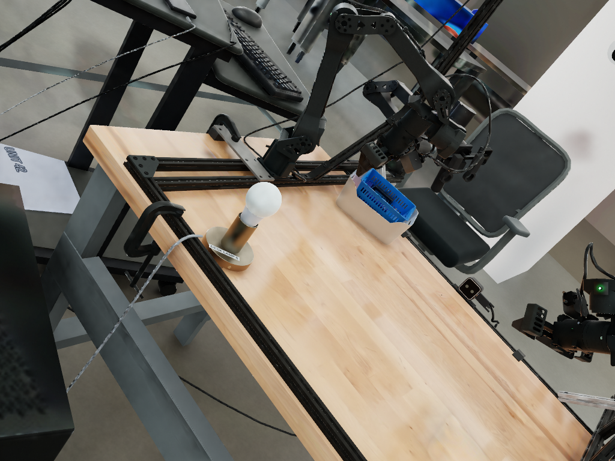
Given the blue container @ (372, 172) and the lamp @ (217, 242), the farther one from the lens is the blue container.
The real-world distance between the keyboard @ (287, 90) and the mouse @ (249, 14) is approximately 1.5 ft.
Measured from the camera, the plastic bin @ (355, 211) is 4.7 ft away.
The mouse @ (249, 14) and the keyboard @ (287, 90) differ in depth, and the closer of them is the keyboard.
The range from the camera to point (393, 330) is 3.8 ft.
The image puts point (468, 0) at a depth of 4.4 ft.
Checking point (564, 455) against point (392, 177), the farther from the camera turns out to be point (392, 177).
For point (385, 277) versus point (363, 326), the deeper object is point (385, 277).
